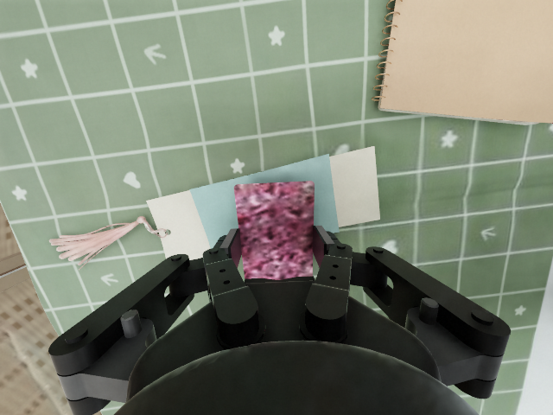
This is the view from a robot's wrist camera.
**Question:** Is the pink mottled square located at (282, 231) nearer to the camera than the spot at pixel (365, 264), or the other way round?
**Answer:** The spot at pixel (365, 264)

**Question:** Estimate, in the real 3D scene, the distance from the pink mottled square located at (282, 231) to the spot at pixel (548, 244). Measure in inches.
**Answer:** 10.9 in

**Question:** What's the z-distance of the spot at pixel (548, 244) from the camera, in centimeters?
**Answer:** 20.6 cm

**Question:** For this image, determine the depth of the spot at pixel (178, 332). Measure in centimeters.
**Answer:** 6.2 cm

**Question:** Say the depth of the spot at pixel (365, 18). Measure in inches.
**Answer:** 6.1 in

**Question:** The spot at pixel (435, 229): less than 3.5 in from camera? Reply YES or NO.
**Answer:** NO

